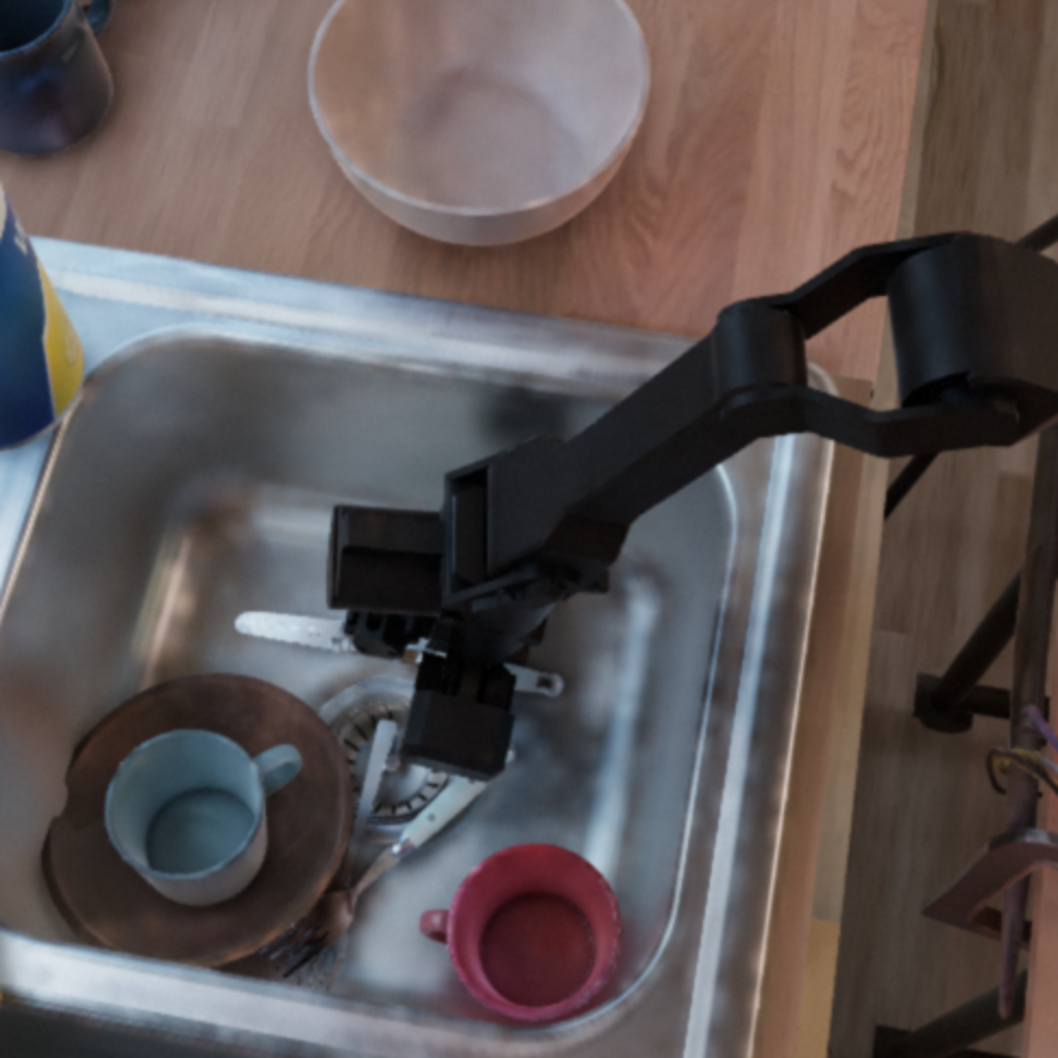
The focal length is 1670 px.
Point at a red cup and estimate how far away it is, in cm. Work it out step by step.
Position in the image: (569, 932)
Edges: (468, 989), (600, 873)
Apparent span = √((600 - 468)² + (989 - 873)²) = 176 px
Actual span ≈ 10.1 cm
Depth = focal length · actual span / apparent span = 1670 · 10.1 / 176 = 95.8 cm
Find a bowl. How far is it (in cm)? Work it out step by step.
Position in the image: (421, 116)
Edges: (329, 12), (622, 159)
Apparent span = √((622 - 329)² + (159 - 12)²) = 328 px
Actual span ≈ 19.6 cm
Depth = focal length · actual span / apparent span = 1670 · 19.6 / 328 = 99.8 cm
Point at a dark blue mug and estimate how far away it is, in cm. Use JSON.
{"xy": [51, 96], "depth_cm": 98.3}
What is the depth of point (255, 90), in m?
1.04
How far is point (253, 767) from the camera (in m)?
0.98
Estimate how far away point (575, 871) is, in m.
0.98
